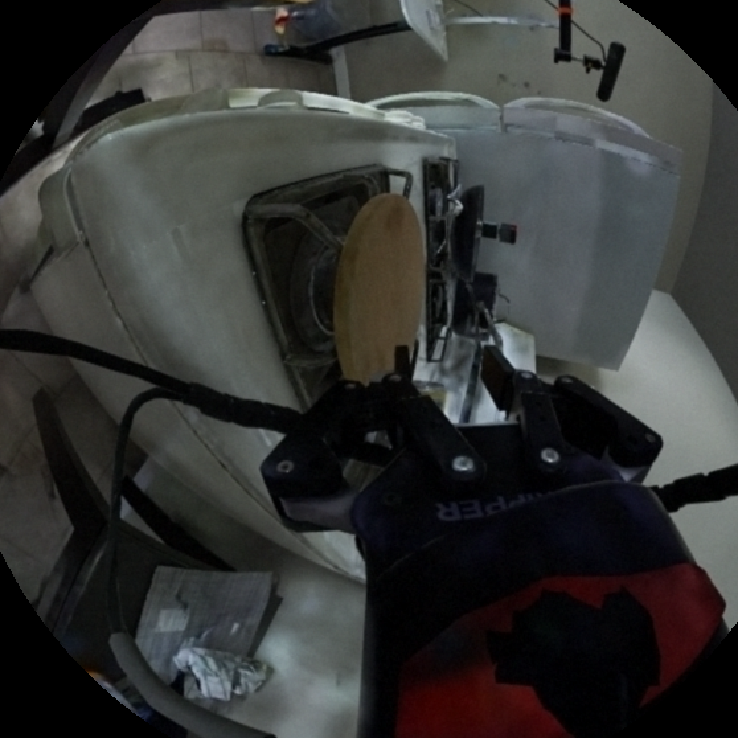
The image puts the grey placemat near (183, 606) at a depth of 27 centimeters.
Going straight from the frying pan near (472, 195) to the stove grate near (266, 208) covers 45 centimeters.
Straight-line distance, the round wooden board near (365, 340) to the grey placemat near (183, 606): 46 centimeters.
Comparing how far the round wooden board near (365, 340) and the frying pan near (472, 195) are from the camera, the nearer is the round wooden board.
Between the spot at (639, 329) and the crumpled white cloth near (241, 665), the distance is 195 centimeters.
